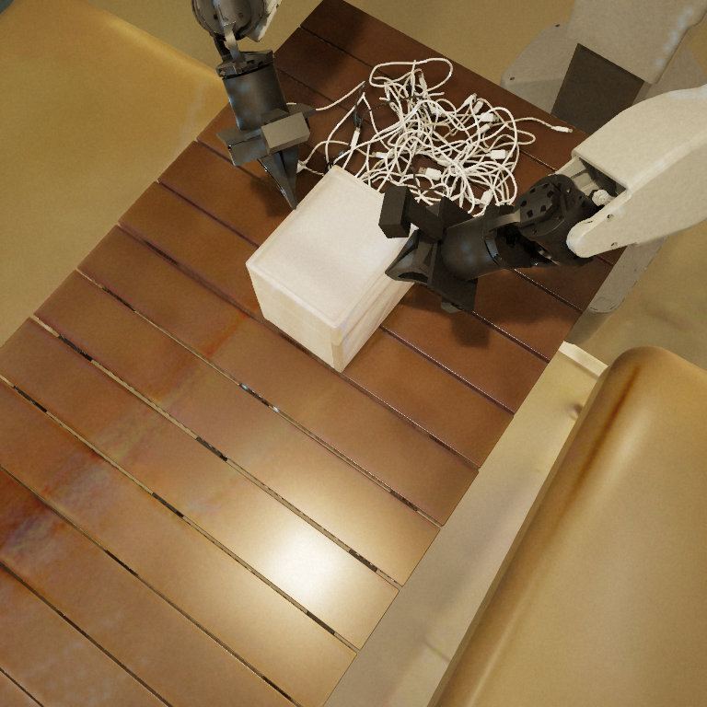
depth at the point at (160, 583) (centimetres): 84.0
depth reading for the point at (513, 243) (centimetres): 69.4
real distance the point at (160, 583) to the point at (513, 681) (centimetres): 58.9
